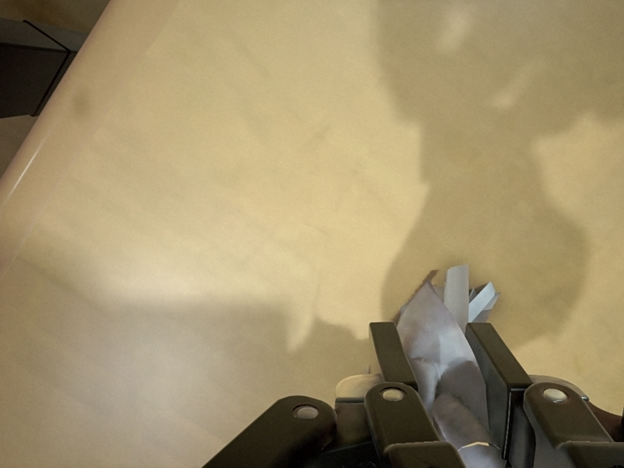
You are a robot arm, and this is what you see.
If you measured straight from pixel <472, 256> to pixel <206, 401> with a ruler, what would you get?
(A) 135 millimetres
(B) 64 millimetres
(A)
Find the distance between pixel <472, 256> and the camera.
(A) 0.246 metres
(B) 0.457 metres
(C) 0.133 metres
(A)
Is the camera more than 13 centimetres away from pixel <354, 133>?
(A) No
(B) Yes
(B)
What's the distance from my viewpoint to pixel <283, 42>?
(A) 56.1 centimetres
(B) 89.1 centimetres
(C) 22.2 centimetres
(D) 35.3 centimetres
(C)
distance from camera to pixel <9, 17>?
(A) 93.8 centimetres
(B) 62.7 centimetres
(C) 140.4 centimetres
(A)
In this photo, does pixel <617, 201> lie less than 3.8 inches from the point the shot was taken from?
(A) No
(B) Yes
(A)
